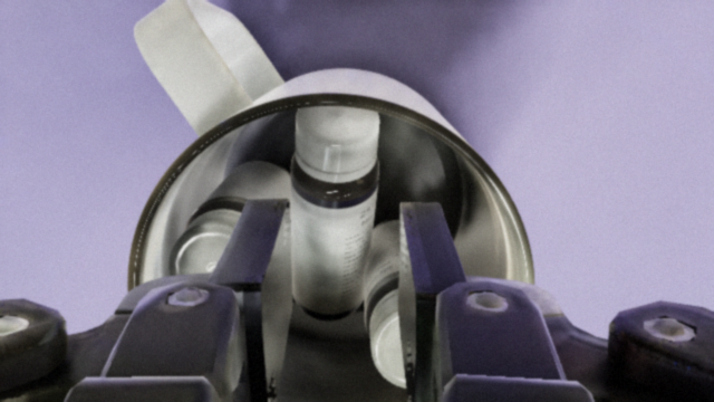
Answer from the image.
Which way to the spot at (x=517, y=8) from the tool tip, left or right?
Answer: Right
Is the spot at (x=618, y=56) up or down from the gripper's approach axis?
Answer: Up
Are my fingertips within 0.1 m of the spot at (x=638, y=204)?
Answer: Nope
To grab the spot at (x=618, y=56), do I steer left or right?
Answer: Right
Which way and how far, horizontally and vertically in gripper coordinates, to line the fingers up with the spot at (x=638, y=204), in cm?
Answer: Right: 10.0 cm, then down: 3.0 cm
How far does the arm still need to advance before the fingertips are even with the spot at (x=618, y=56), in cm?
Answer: 11.7 cm
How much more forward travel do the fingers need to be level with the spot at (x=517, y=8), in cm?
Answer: 11.8 cm
